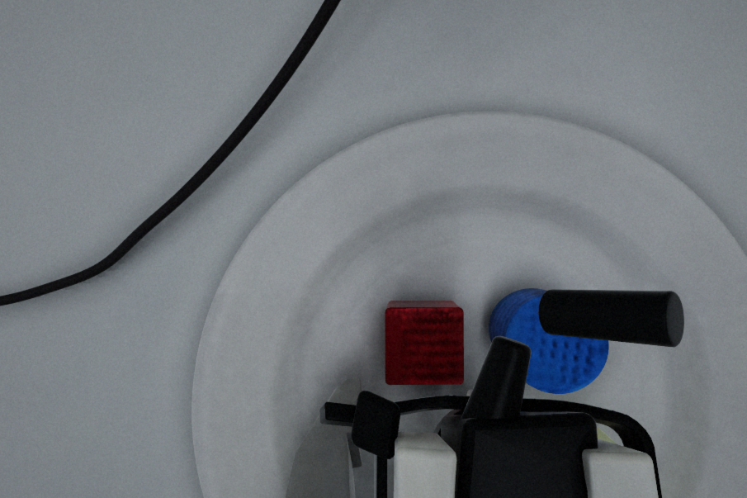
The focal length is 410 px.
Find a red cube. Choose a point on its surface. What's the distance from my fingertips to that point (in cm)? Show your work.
Where the fingertips would meet: at (414, 389), depth ≈ 10.8 cm
Red cube: at (409, 333), depth ≈ 10.5 cm
Ahead = object depth − fingertip depth = 10.5 − 10.8 = -0.3 cm
Right of the fingertips ≈ -0.1 cm
Down from the fingertips ≈ -1.5 cm
Straight-line distance = √(ahead² + right² + down²) = √((-0.3)² + (-0.1)² + (-1.5)²) = 1.5 cm
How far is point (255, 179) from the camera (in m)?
0.129
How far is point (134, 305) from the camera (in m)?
0.128
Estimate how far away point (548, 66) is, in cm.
12.9
